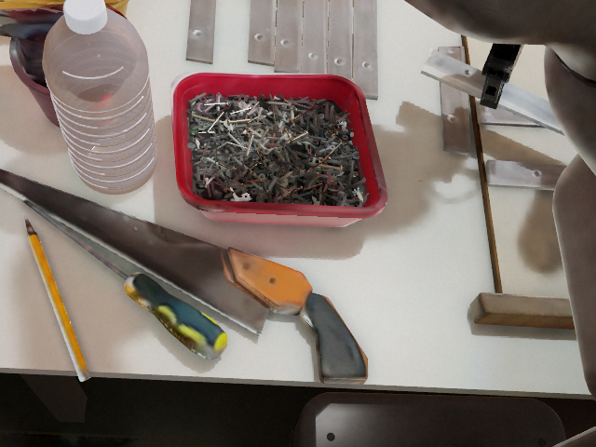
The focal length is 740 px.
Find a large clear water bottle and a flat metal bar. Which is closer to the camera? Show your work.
Large clear water bottle: pixel (114, 105), depth ≈ 63.6 cm
Flat metal bar: pixel (367, 38), depth ≈ 89.1 cm
Comparison: 63.6 < 89.1
Answer: large clear water bottle
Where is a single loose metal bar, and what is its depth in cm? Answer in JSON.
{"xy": [452, 71], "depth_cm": 78.0}
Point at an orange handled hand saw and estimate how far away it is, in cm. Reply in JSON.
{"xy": [230, 287], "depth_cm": 72.9}
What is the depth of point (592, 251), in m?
0.430
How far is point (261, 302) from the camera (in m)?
0.723
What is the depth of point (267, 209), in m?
0.707
